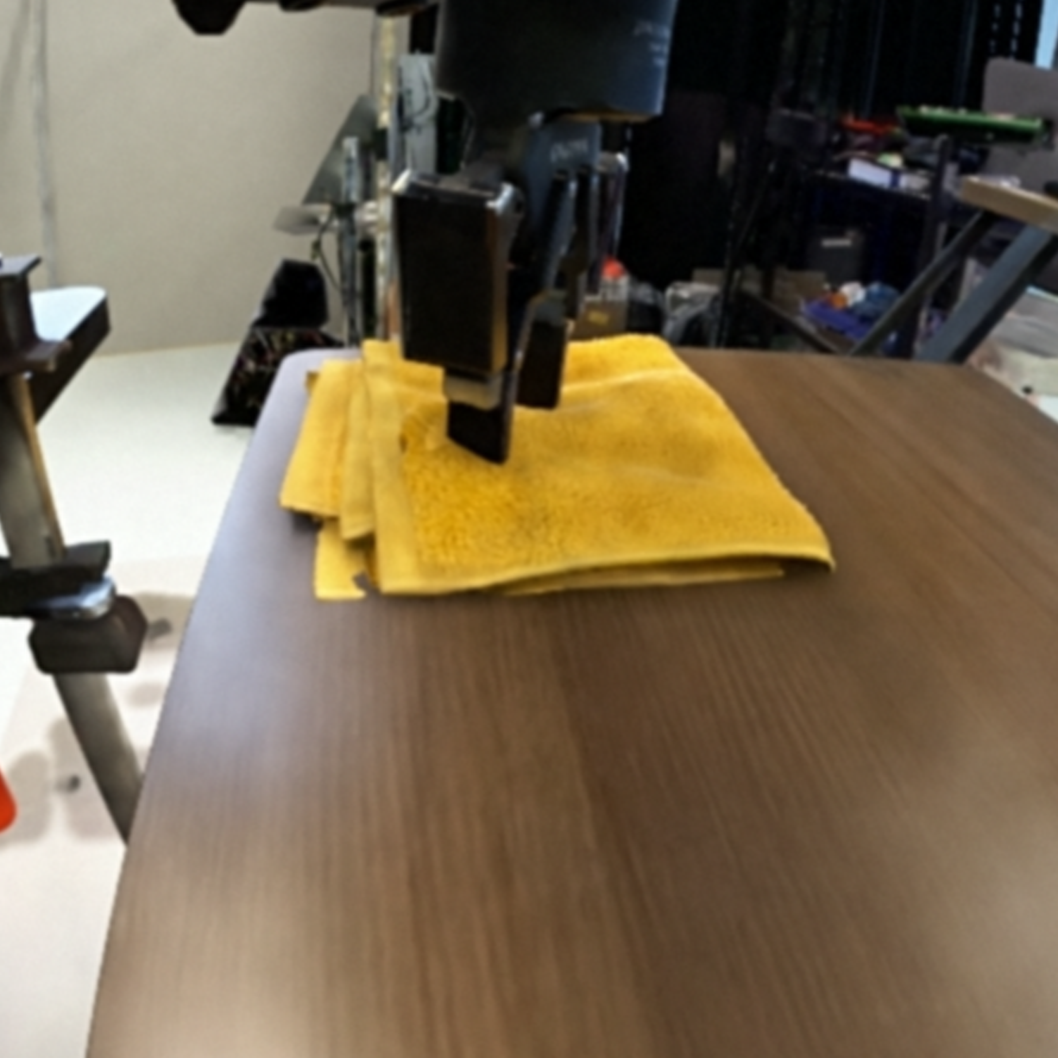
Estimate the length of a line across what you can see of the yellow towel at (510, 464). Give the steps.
Actual size ≈ 17.9 cm
Edge pixels: (287, 472), (760, 456)
Apparent size = √((760 - 287)² + (472 - 456)²) = 473 px
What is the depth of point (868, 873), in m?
0.176
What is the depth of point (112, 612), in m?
0.227
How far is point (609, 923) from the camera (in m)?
0.163
